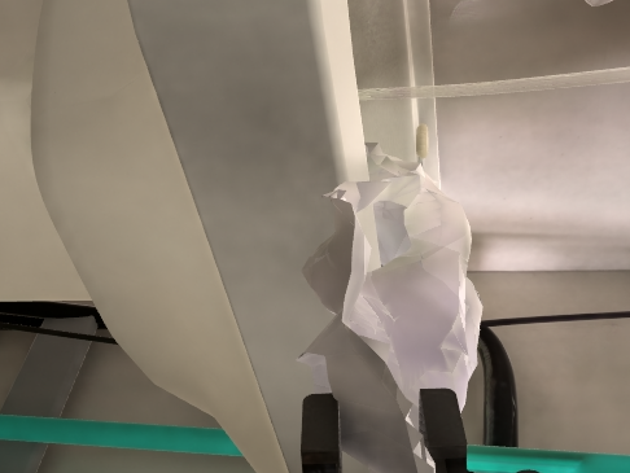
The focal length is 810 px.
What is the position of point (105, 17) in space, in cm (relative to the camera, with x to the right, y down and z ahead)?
(-10.5, -11.0, 40.7)

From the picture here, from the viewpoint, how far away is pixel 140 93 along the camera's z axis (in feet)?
1.147

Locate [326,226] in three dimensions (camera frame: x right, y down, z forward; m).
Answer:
(0.003, -0.003, 0.246)

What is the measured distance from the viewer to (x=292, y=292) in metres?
0.269

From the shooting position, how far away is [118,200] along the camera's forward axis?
40.8cm

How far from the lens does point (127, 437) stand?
85.2 centimetres

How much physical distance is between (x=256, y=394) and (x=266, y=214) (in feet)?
0.640

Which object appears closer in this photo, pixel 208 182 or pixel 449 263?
pixel 208 182

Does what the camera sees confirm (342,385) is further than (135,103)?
No

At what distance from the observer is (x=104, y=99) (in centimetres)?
40.0

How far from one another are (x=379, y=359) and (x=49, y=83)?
12.90 inches

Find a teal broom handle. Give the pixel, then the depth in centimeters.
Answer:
(38,425), 87.4 centimeters

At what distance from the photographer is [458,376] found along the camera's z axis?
228mm

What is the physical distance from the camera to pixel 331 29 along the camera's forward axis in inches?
8.30

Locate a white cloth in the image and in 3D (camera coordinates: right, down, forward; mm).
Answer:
(418,281), at (33, 15, 259)

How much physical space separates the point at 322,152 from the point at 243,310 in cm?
7.7

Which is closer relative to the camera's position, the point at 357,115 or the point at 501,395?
the point at 357,115

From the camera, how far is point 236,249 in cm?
25.8

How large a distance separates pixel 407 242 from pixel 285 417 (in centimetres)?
9.0
